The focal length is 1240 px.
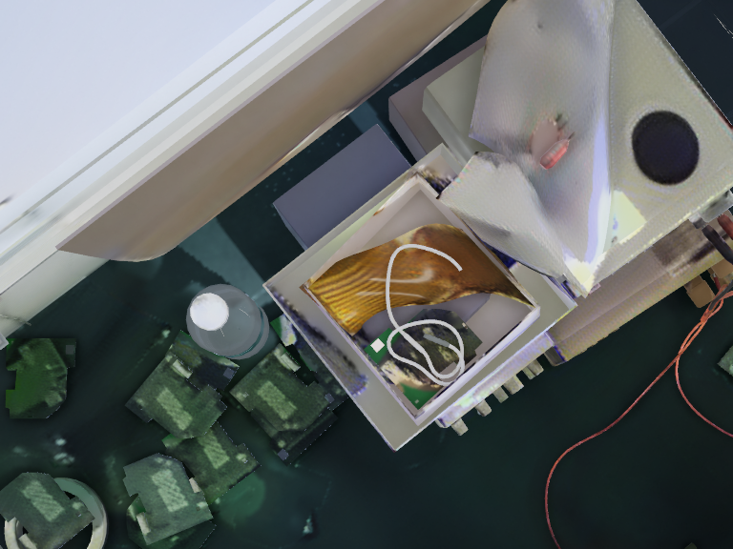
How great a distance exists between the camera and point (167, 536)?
1.226m

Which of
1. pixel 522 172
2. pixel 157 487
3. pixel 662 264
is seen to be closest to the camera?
pixel 522 172

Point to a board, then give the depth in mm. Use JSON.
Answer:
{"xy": [203, 365], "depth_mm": 1246}

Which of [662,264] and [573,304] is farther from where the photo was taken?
[662,264]

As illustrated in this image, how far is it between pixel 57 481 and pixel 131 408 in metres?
0.100

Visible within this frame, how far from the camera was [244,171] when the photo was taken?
1.005 meters

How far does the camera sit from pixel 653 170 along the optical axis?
106.9 centimetres

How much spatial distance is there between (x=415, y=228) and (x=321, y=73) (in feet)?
0.700

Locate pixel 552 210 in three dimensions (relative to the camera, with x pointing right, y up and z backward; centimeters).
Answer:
(15.8, 5.5, -106.1)

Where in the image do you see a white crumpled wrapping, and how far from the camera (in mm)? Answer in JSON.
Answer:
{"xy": [561, 230], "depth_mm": 1059}

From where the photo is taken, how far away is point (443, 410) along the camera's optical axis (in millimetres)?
1094

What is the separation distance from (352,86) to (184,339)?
1.188 feet

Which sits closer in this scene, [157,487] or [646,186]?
[646,186]

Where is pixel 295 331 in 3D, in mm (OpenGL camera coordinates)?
(-71, -57, -1247)

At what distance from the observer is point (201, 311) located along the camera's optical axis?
1046 millimetres

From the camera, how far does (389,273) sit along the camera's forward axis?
3.533 feet

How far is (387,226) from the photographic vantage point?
3.634ft

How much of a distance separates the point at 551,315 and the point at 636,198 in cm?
12.7

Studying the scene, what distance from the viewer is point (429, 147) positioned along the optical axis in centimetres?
117.5
